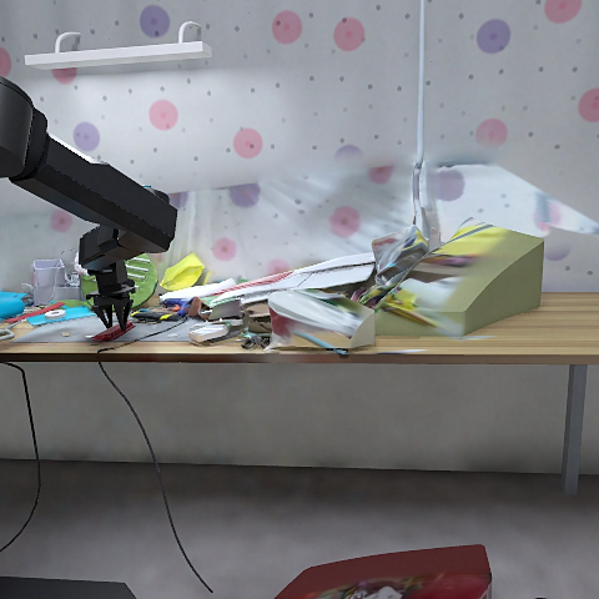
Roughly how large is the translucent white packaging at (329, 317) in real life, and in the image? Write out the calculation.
Physical span ≈ 22.4 cm
Edges: (271, 320), (375, 316)
Apparent span = sqrt((375 - 271)^2 + (320 - 316)^2) = 104 px
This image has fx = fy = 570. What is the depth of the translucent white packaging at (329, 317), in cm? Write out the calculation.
Distance = focal length * physical span / apparent span = 570 * 22.4 / 104 = 122.8 cm
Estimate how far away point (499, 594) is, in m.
1.473
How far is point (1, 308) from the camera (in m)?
1.562
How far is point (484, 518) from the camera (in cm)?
179.0
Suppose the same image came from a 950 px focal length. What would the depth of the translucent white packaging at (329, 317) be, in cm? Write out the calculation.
Distance = focal length * physical span / apparent span = 950 * 22.4 / 104 = 204.6 cm
